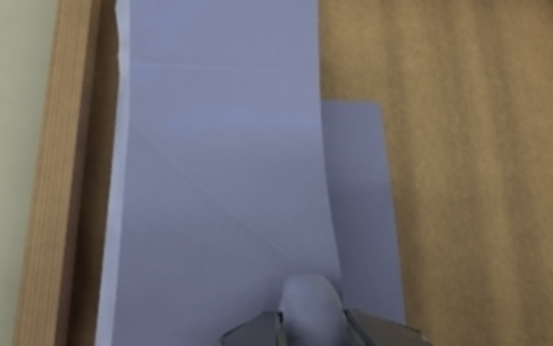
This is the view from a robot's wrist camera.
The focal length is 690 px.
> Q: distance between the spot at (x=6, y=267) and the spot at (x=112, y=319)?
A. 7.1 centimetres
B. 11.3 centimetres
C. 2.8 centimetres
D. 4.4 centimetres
A
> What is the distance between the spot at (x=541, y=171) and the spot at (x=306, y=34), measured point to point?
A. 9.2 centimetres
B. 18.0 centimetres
A
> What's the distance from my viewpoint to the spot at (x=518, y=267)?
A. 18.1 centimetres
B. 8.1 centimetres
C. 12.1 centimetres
A
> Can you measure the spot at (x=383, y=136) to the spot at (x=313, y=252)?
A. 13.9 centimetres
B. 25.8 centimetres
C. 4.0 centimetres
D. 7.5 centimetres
D
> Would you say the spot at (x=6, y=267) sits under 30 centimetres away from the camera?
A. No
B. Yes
B
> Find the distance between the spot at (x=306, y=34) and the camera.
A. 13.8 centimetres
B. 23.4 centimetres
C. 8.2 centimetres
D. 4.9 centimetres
A
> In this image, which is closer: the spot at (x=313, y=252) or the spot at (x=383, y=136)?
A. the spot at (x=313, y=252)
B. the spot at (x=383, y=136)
A
